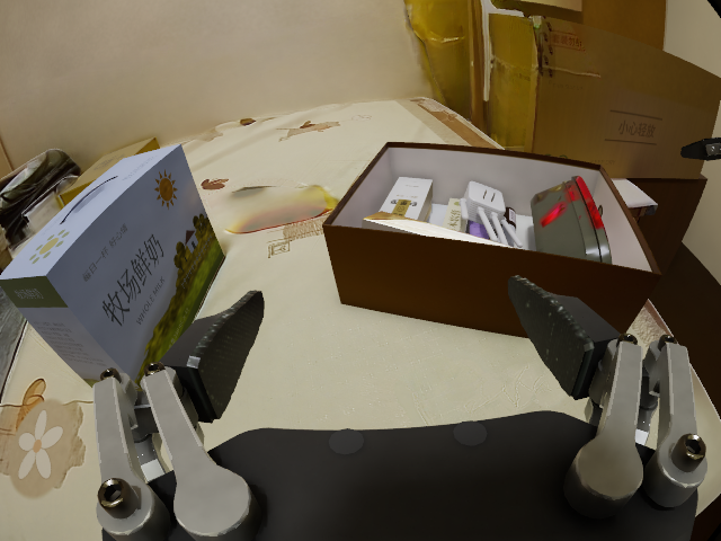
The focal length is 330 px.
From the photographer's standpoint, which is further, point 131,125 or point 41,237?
point 131,125

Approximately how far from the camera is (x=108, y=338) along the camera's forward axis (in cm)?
24.6

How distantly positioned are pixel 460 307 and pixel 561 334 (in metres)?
0.258

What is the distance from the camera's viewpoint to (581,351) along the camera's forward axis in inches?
2.73

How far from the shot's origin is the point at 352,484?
0.131 feet

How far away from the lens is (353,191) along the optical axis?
38.4cm

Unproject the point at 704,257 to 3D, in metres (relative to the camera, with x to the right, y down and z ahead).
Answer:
(1.764, -0.066, 1.008)

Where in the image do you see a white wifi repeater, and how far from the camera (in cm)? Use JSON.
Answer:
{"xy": [489, 211], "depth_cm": 41.6}

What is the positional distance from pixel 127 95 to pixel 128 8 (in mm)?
372

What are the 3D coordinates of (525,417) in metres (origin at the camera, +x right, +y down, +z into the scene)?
(0.029, 0.026, 0.048)

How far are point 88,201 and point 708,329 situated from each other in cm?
183.0

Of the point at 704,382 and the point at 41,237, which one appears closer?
the point at 41,237

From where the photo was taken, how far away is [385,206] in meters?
0.449

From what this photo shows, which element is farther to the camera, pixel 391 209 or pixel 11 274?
pixel 391 209

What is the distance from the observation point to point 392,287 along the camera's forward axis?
349 millimetres

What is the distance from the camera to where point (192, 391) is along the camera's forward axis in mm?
75

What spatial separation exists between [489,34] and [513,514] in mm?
969

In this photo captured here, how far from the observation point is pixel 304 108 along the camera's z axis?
1142 millimetres
